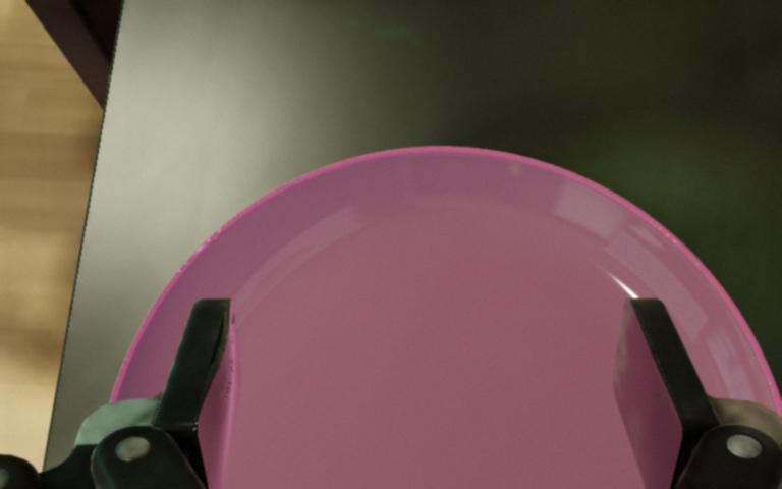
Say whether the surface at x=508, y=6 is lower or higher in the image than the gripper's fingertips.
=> higher
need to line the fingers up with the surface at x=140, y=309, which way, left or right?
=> left
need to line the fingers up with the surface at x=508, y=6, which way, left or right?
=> right
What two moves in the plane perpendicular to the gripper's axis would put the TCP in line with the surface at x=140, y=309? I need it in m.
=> left: 0.084, down: 0.056
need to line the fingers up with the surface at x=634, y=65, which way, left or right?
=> right
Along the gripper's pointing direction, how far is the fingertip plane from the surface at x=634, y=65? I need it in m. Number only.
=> 0.144
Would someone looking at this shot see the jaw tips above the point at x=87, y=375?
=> yes
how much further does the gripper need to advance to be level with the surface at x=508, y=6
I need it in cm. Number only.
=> 16.1
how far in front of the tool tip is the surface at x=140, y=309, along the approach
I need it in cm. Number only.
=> 8.6
